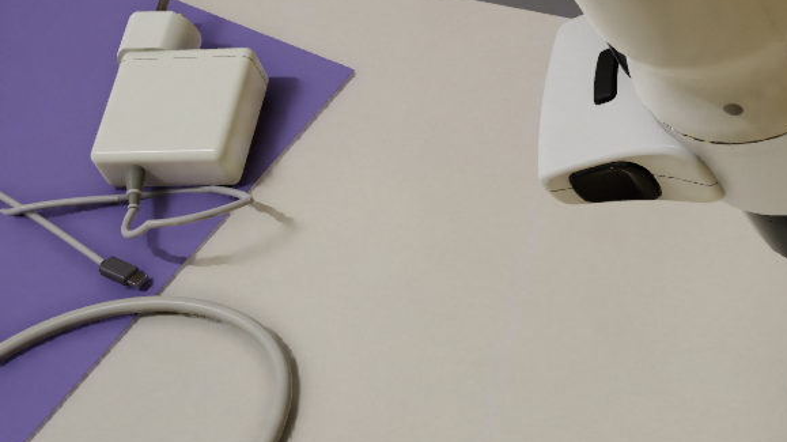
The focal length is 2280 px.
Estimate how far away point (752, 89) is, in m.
0.682
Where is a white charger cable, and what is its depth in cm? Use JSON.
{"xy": [120, 268], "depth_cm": 105.3}
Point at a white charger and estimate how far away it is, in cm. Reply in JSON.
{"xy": [174, 93], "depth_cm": 108.4}
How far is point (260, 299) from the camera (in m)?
1.035
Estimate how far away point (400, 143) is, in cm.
107.7
